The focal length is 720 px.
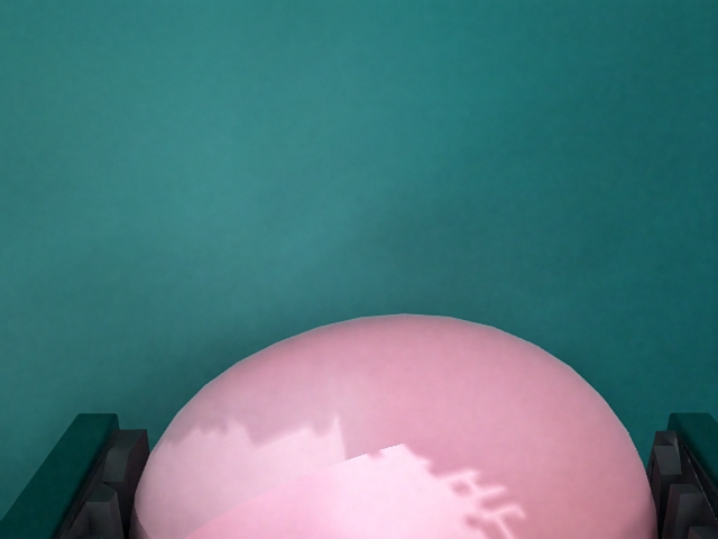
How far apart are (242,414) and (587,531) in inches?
1.19

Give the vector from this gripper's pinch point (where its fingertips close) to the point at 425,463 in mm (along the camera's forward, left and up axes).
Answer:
(-22, -2, 11)

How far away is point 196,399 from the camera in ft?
0.209

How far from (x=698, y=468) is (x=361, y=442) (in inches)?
1.32

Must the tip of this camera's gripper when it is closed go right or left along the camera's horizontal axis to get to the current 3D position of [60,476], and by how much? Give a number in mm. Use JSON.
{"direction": "left", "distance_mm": 31}

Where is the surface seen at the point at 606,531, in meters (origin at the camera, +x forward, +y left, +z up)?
(0.060, -0.021, -0.022)

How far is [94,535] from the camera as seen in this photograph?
0.206 ft

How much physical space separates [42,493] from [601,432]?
1.91 inches

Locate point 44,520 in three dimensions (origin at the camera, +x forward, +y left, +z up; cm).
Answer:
(6.0, 2.6, -2.1)

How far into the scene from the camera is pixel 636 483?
63mm

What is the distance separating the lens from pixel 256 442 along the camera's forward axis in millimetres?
58

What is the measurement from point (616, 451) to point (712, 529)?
0.010 meters

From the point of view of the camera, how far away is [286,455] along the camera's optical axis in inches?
2.26

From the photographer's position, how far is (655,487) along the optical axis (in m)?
0.069

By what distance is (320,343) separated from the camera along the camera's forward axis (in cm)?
6.1

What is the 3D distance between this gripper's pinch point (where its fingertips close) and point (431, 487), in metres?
0.024

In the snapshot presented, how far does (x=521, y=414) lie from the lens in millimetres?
58

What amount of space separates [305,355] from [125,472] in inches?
0.85

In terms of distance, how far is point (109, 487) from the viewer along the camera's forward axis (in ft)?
0.211

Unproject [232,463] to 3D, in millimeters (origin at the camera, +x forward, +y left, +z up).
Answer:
(59, 10, -16)

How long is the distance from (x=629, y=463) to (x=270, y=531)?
0.102ft
